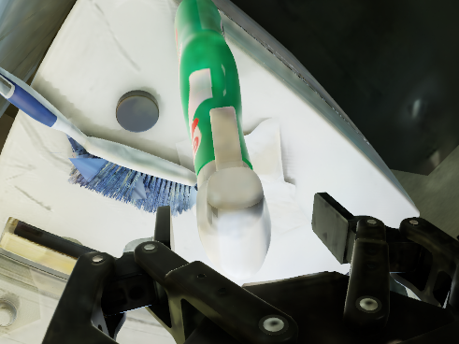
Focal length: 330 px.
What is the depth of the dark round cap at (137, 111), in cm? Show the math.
Physical size ≈ 4.9 cm
Endpoints: (116, 111), (158, 111)
Apparent size = 158 − 116 = 42 px
Depth = focal length × physical size / apparent size = 330 × 4.9 / 42 = 38.5 cm
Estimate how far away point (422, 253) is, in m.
0.120
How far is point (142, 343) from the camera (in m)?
0.599
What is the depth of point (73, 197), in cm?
45.0
